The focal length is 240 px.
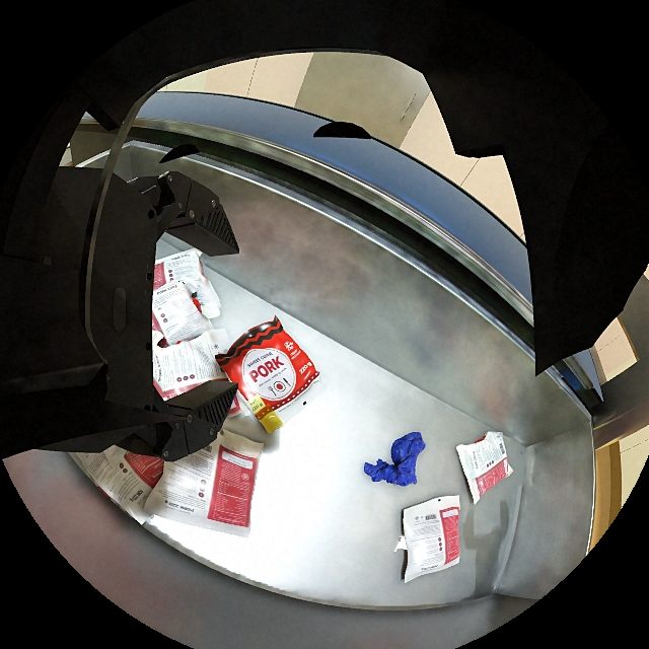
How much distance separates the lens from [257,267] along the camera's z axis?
408 mm

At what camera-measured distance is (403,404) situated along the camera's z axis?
1.457 feet

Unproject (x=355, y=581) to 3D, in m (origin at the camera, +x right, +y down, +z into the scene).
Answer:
(0.050, 0.416, 0.227)

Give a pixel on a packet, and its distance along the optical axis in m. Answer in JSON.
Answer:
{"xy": [124, 477], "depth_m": 0.193}

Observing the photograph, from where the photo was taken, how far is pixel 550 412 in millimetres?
352

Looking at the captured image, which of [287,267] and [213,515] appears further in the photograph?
[287,267]

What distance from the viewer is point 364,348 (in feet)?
1.471

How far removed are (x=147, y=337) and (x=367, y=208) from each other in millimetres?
318

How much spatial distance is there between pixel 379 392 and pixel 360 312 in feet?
0.546

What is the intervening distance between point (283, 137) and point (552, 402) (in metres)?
0.732

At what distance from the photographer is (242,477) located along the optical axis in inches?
11.05

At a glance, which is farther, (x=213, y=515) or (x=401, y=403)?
(x=401, y=403)

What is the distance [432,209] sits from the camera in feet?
1.054

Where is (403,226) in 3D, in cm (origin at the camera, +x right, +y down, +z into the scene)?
(11.0, -13.7, 30.6)

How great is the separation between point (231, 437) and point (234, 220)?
0.340 m

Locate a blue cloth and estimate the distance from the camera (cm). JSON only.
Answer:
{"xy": [392, 473], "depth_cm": 34.2}

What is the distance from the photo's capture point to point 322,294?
0.393 metres

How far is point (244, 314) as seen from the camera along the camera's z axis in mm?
439

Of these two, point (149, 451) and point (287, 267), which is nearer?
point (149, 451)
